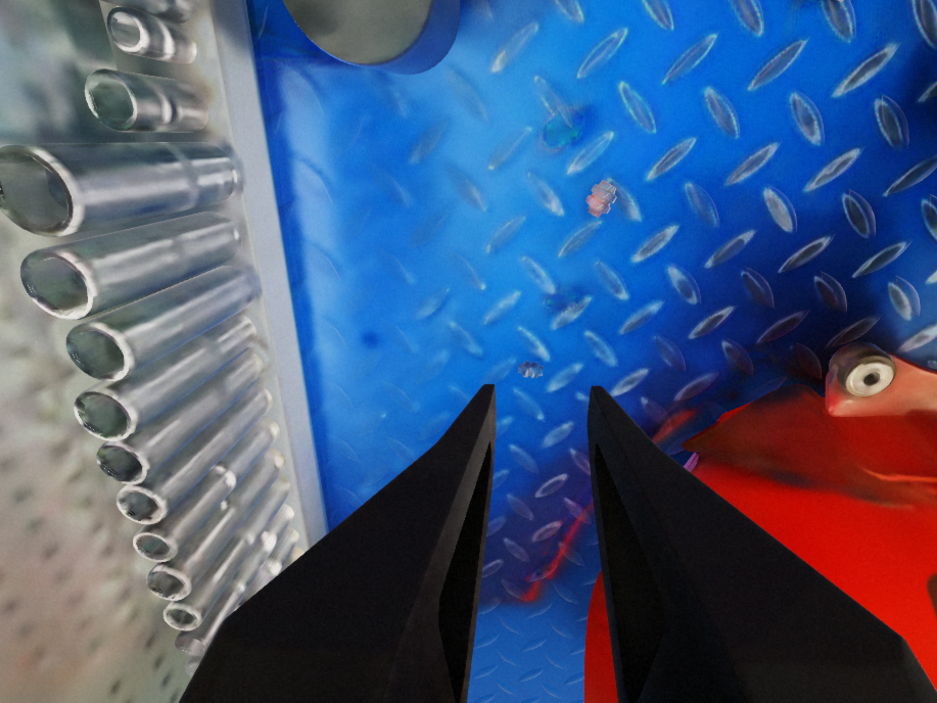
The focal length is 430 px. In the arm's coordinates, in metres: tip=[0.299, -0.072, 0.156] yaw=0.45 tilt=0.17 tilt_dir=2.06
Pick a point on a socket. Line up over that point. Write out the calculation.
Socket: at (102, 179)
Going straight down, the gripper lands at: (539, 262)
Gap right in the picture ≈ -0.142 m
Gap up in the picture ≈ 0.054 m
Picture right, in the arm's axes = (cos(yaw), sin(yaw)) = (cos(0.45), sin(0.45)) = (0.900, 0.435)
Picture up, in the arm's axes = (-sin(yaw), cos(yaw)) = (-0.435, 0.900)
Move = gap right · picture right + gap up · picture up = -0.142 · (0.900, 0.435) + 0.054 · (-0.435, 0.900) = (-0.151, -0.013) m
Goal = tip + move = (0.299, -0.072) + (-0.151, -0.013) = (0.148, -0.085) m
Distance to move = √((-0.151)² + (-0.013)²) = 0.152 m
Lined up before the move (within 0.02 m)? 0.152 ≥ 0.02, so no
